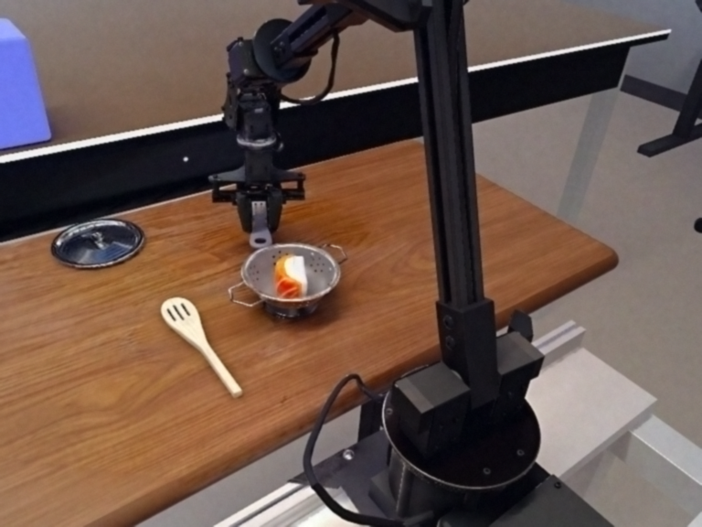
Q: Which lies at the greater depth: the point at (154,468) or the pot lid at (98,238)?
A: The pot lid at (98,238).
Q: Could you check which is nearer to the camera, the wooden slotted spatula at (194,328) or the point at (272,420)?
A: The point at (272,420).
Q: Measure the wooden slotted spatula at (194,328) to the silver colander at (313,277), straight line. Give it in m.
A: ~0.132m.
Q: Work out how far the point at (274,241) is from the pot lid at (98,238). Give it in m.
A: ~0.195m.
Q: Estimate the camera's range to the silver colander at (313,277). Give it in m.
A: ~0.620m.
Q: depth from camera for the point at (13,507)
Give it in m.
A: ~0.410m.
